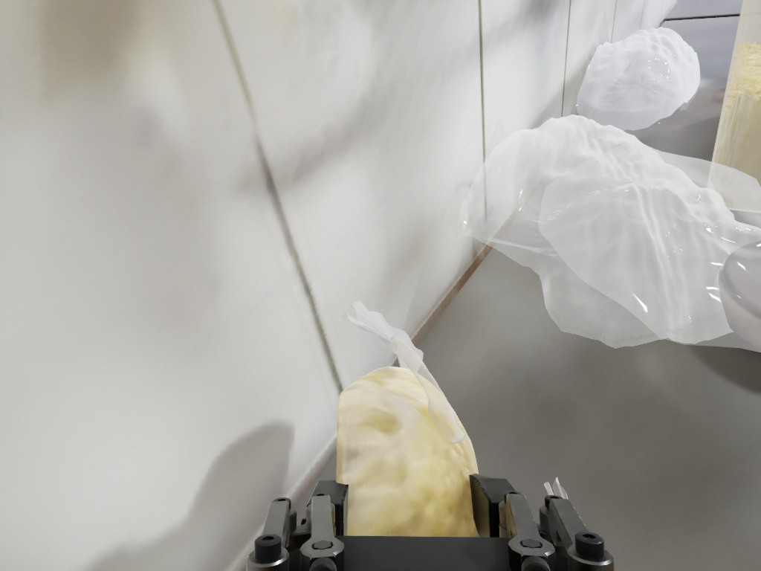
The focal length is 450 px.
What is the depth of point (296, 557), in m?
0.12
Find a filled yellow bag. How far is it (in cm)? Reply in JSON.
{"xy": [410, 441], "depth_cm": 19.4}
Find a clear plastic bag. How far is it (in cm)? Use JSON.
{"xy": [654, 259], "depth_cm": 40.6}
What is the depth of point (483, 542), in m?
0.13
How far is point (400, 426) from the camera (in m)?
0.20
